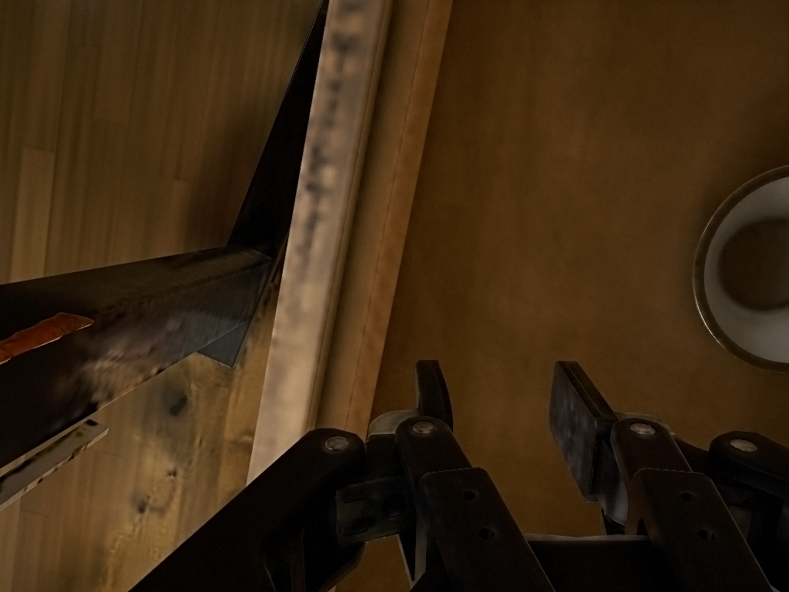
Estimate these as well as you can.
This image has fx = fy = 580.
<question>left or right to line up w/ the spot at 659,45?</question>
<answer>Right.</answer>
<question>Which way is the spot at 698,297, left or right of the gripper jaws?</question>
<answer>Right.</answer>
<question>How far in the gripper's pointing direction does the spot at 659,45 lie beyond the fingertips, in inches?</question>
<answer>About 11.5 inches.</answer>
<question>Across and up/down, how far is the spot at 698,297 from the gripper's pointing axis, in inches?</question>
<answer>Right by 7.0 inches / down by 1.5 inches.</answer>
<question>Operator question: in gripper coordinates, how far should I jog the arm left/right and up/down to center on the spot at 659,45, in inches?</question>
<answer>Right by 6.4 inches / up by 5.1 inches.</answer>
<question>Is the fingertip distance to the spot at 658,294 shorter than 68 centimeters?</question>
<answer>Yes.</answer>
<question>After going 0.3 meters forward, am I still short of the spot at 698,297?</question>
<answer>No.</answer>
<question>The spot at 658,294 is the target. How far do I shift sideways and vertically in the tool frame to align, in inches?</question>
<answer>Right by 6.8 inches / down by 2.0 inches.</answer>
